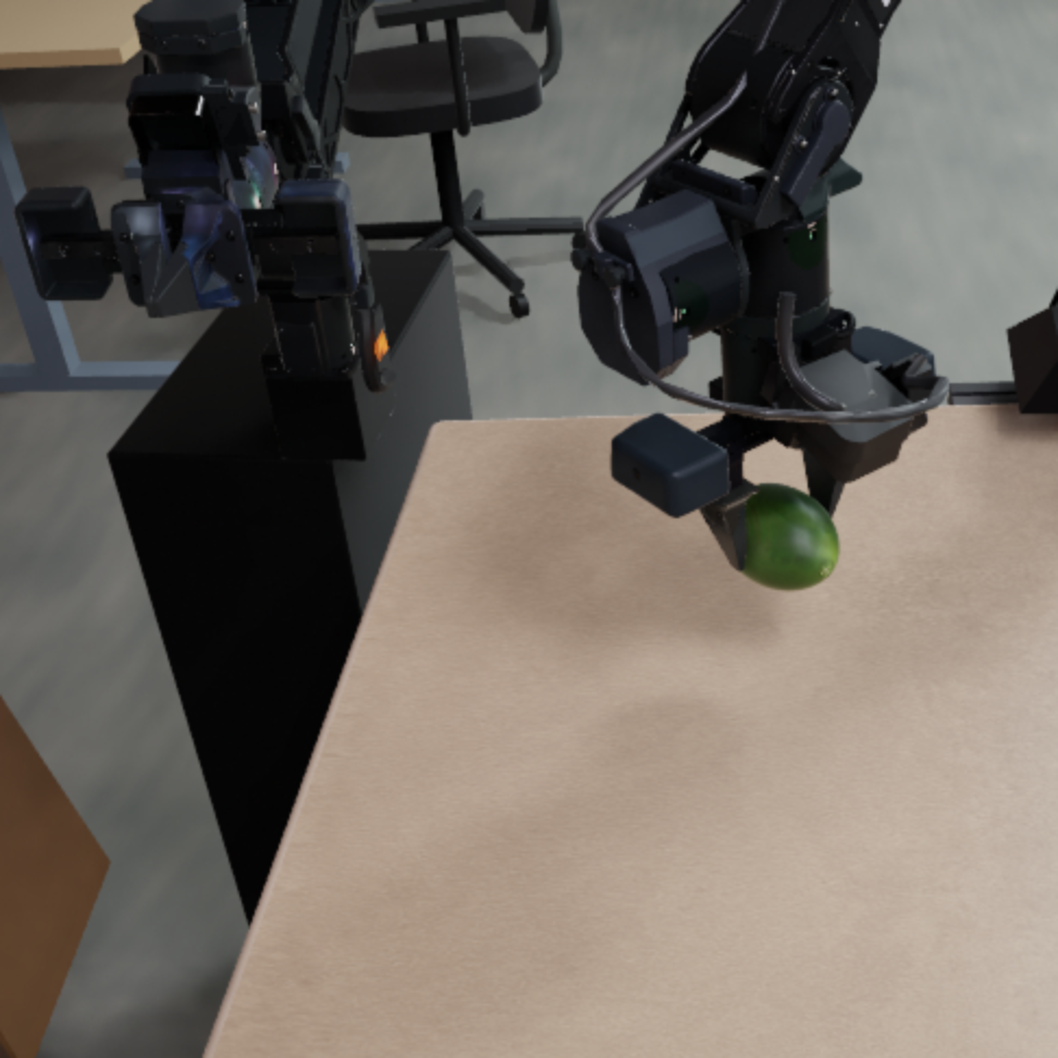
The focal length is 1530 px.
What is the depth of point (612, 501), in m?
1.076
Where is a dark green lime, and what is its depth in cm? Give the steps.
Location: (802, 534)
Edge pixels: (788, 591), (794, 487)
Apparent span = √((794 − 788)² + (591 − 487)²) = 104 px
True span ≈ 5.9 cm
Distance from the camera = focal length × true span ÷ apparent span = 1530 × 5.9 ÷ 104 = 86.8 cm
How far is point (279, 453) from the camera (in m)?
1.225
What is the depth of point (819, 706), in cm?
88.6
